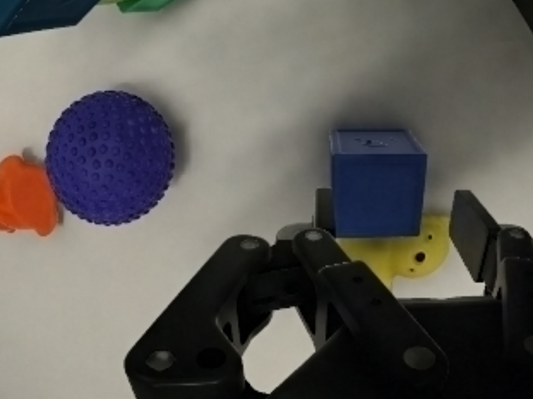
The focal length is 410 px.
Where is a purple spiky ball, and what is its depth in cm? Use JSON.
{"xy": [89, 148], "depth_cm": 19.6}
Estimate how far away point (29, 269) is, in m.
0.33
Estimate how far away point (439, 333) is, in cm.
8.3
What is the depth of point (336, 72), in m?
0.26
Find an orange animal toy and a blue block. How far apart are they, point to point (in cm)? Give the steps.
Orange animal toy: pixel (16, 189), depth ≈ 25.4 cm
Blue block: pixel (367, 201), depth ≈ 23.7 cm
Gap across the image ≈ 25.7 cm
Depth gap = 25.4 - 23.7 = 1.7 cm
Straight-line distance = sqrt(gap across the image^2 + depth gap^2) = sqrt(25.7^2 + 1.7^2) = 25.8 cm
